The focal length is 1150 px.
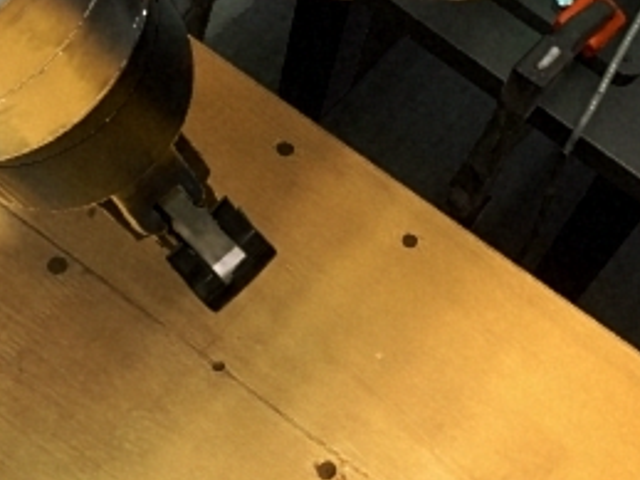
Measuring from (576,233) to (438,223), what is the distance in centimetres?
83.3

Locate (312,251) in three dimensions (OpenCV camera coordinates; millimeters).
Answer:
(-4, 6, 570)

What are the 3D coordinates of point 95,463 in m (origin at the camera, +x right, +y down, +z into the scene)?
(-0.098, 0.098, 0.497)

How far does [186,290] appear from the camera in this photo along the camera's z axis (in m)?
0.547

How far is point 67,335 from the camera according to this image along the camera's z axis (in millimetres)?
526

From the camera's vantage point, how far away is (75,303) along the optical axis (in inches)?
21.05

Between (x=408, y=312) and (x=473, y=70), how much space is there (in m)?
0.183

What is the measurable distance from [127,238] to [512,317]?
19.3 centimetres

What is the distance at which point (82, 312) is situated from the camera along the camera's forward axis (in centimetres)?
53.3

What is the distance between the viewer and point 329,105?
5.124 feet

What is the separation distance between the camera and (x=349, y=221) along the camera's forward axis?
1.909 feet

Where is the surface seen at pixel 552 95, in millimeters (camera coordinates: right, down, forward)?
(134, -83, 666)

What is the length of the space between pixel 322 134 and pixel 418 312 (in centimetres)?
11.1

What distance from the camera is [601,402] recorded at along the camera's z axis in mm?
553

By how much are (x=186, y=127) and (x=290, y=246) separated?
0.085 m

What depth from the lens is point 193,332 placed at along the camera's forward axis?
53.7 cm

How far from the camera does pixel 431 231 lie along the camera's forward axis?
587 millimetres
